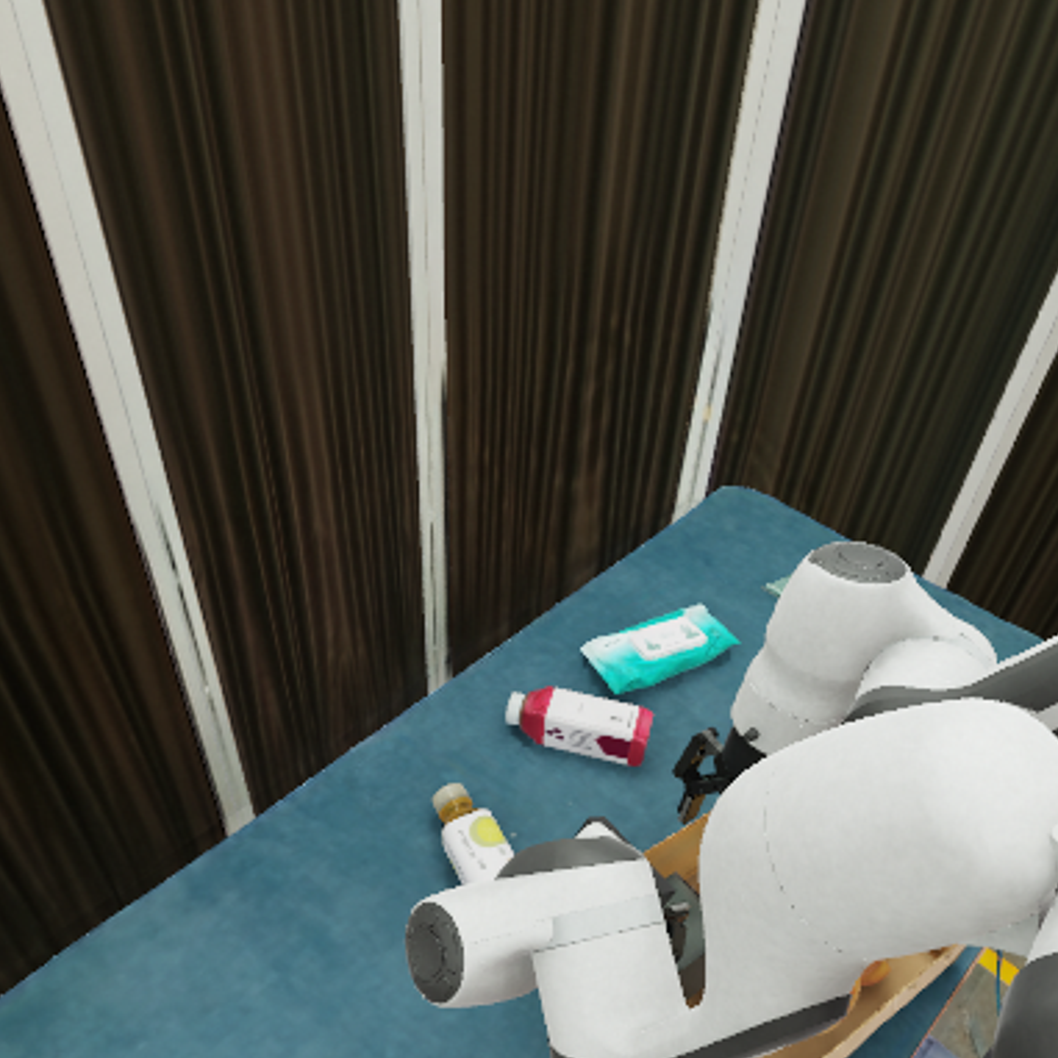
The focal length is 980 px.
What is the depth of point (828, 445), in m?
1.886
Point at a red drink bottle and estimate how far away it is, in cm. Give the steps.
Pixel: (562, 706)
Endpoints: (519, 709), (646, 738)
Size in the image = √((646 − 519)² + (738 − 709)²) = 130 px
Actual size ≈ 16.1 cm
Distance = focal length × actual size / size in the image = 980 × 16.1 / 130 = 121.4 cm
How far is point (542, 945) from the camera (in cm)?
65.2
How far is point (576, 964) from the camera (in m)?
0.639
